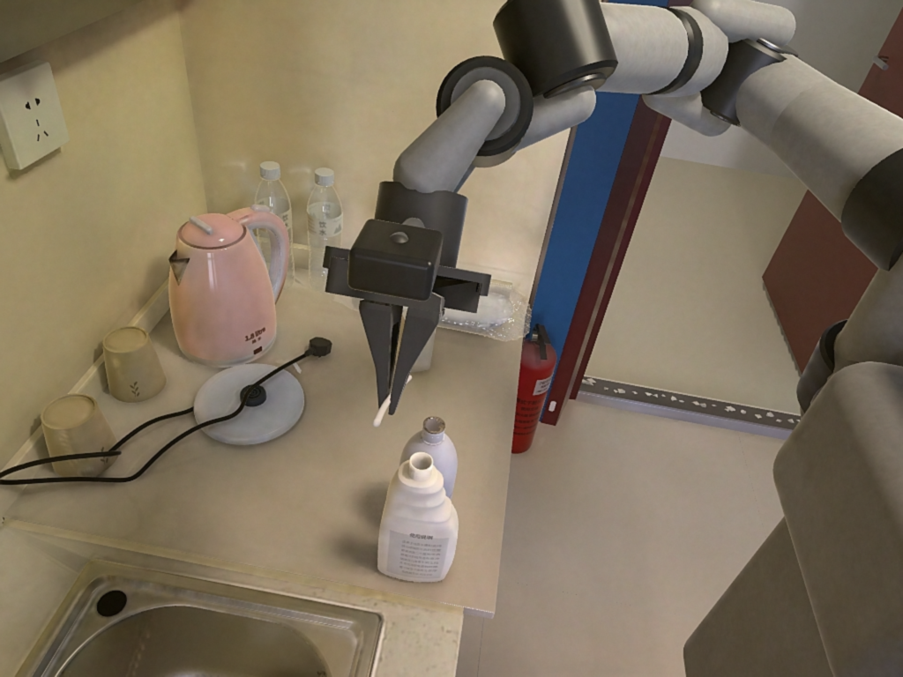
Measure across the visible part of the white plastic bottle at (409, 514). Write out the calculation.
Actual size ≈ 8.7 cm
Endpoints: (382, 511), (458, 522)
Size in pixels = sqrt((458 - 382)^2 + (522 - 511)^2) = 77 px
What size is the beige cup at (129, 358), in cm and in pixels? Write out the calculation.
Actual size ≈ 11.2 cm
Endpoints: (119, 327), (143, 400)
Size in pixels = sqrt((143 - 119)^2 + (400 - 327)^2) = 77 px
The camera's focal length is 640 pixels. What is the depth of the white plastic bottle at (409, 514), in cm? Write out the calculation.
Depth = focal length * actual size / size in pixels = 640 * 8.7 / 77 = 72.3 cm
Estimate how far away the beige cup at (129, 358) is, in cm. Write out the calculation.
Depth = focal length * actual size / size in pixels = 640 * 11.2 / 77 = 93.1 cm
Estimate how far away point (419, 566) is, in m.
0.748
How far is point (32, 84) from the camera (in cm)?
68.9
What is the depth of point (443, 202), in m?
0.384
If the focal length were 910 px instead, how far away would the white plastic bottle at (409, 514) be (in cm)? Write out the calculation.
Depth = focal length * actual size / size in pixels = 910 * 8.7 / 77 = 102.8 cm
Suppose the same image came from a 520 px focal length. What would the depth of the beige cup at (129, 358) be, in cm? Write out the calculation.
Depth = focal length * actual size / size in pixels = 520 * 11.2 / 77 = 75.6 cm
